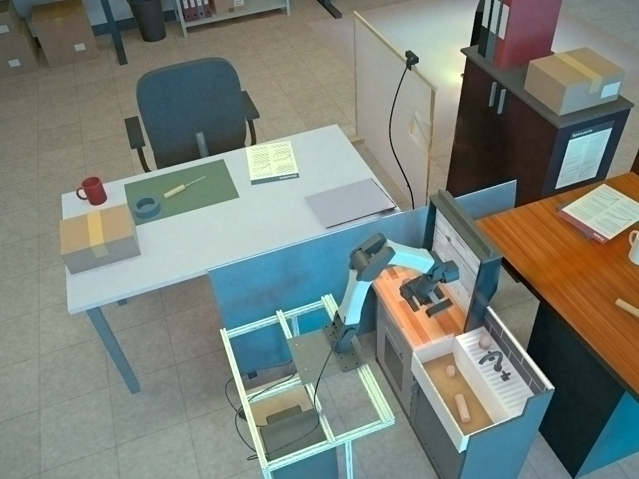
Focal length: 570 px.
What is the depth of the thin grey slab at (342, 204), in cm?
239.9
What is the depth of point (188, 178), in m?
2.492
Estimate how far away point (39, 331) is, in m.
2.830
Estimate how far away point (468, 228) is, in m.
1.842
